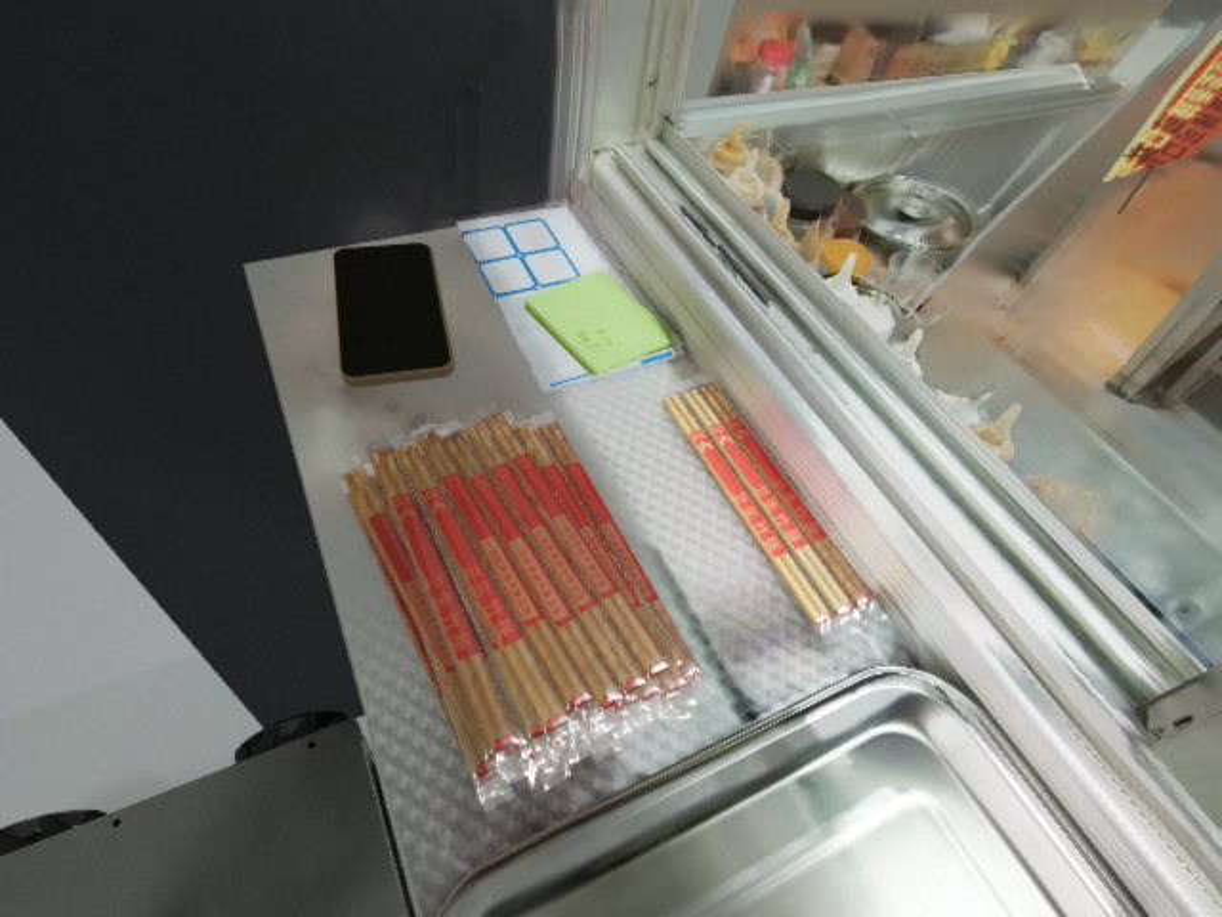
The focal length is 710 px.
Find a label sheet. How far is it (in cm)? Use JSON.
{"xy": [531, 249], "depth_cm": 60.8}
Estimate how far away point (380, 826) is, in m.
0.905
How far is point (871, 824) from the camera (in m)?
0.346
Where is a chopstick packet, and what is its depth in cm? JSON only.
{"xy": [579, 690], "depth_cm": 34.6}
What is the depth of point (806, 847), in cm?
33.6
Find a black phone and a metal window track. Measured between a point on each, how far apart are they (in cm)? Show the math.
Black phone: at (375, 304), depth ~ 53.7 cm
Metal window track: at (816, 398), depth ~ 45.8 cm
Offset across the image ~ 31.9 cm
Depth offset = 53.7 - 45.8 = 7.9 cm
Total distance = sqrt(offset across the image**2 + depth offset**2) = sqrt(31.9**2 + 7.9**2) = 32.9 cm
